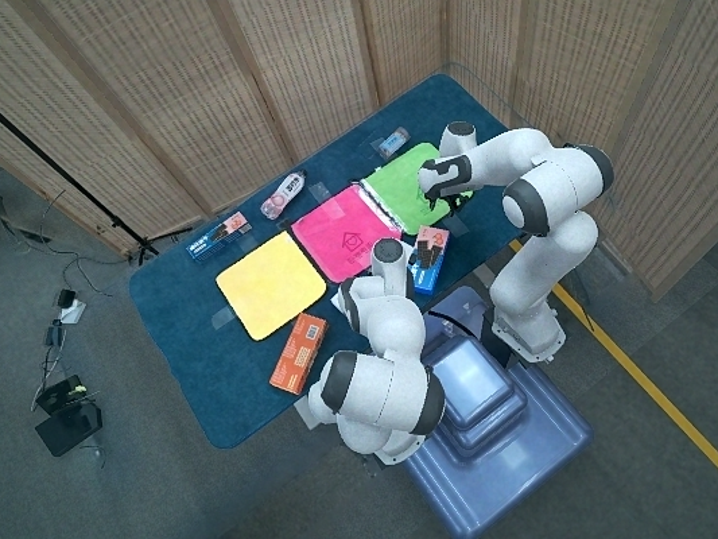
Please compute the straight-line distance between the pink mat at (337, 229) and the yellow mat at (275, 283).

0.28 meters

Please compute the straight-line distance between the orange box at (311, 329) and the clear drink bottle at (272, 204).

0.47 meters

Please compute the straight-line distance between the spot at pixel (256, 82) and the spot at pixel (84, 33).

0.57 meters

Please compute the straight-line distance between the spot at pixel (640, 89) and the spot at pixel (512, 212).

1.10 meters

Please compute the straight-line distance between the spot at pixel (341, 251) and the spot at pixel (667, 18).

1.18 meters

